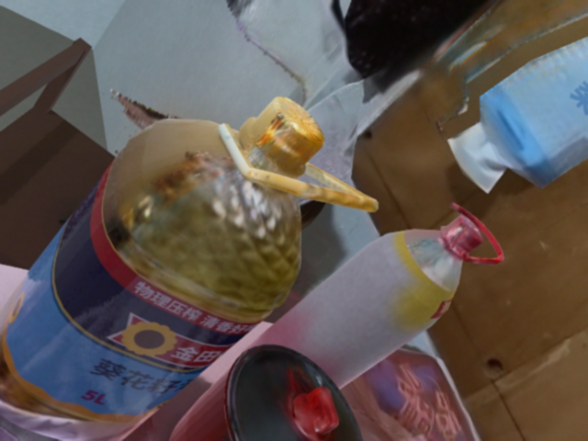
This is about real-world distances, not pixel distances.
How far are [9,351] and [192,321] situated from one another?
0.154 meters

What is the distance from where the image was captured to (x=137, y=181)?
36.3 cm

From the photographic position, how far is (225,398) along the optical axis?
1.561ft

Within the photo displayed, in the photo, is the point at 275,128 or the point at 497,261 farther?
the point at 497,261

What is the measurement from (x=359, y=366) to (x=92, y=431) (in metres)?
0.264

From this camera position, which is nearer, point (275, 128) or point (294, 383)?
point (275, 128)

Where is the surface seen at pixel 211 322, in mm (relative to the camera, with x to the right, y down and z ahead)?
(-56, 70, 391)

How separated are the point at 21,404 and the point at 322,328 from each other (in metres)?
0.280

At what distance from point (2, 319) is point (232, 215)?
24.2 cm

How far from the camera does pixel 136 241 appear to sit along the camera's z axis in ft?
1.154

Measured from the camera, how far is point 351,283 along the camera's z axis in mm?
568

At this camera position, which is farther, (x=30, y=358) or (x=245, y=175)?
(x=30, y=358)

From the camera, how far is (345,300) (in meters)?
0.568

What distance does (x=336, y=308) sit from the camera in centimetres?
57.4

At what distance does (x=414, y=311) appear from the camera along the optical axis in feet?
1.782

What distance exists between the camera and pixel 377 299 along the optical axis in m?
0.547

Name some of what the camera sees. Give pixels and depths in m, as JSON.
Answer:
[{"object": "large yellow oil bottle", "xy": [135, 310], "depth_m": 0.378}]

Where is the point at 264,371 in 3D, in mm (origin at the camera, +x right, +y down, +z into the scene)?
(-27, 136, 515)
